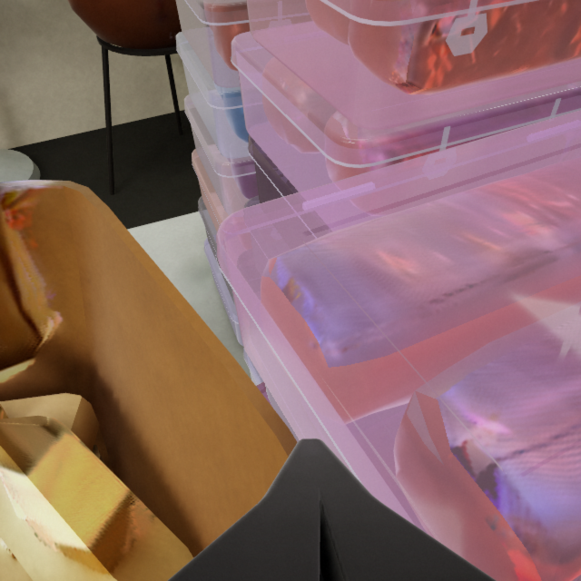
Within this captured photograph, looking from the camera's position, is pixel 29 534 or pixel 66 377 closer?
pixel 29 534

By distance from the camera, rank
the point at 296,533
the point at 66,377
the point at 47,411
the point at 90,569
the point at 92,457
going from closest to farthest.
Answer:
the point at 296,533
the point at 90,569
the point at 92,457
the point at 47,411
the point at 66,377

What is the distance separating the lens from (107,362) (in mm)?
316

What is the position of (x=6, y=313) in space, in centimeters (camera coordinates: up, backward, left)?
(-1.3, -30.9, 15.9)

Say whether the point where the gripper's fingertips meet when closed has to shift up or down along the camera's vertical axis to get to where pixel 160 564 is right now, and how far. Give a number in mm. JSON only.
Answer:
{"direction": "down", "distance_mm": 72}

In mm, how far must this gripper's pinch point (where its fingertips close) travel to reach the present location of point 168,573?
138

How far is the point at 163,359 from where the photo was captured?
0.756 feet

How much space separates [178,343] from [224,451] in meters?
0.04

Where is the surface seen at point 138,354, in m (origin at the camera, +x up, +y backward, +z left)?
(-0.030, -0.259, 0.071)

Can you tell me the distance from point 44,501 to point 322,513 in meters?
0.19

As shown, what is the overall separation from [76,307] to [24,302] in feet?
0.09

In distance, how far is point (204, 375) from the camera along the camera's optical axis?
0.20 m

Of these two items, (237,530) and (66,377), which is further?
(66,377)

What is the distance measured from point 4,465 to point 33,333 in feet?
0.35

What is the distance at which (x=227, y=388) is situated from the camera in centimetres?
18.4

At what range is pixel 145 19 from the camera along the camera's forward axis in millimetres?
1096

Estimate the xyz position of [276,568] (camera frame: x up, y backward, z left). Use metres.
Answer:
(-0.026, -0.052, 0.001)

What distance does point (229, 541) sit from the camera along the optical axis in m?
0.06

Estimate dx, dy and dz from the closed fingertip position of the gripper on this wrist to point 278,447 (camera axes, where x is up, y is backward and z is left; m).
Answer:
(-0.012, -0.055, 0.007)

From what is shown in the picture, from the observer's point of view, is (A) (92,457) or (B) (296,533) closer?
(B) (296,533)

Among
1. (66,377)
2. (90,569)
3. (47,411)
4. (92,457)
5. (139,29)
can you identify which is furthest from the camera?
(139,29)

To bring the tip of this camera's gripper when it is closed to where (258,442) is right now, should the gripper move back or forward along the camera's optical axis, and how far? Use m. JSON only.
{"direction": "forward", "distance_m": 0.067}

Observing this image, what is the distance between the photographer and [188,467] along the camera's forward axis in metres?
0.23

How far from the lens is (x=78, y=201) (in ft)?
0.84

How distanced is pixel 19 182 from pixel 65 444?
0.414ft

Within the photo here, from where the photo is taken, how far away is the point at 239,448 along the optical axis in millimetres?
188
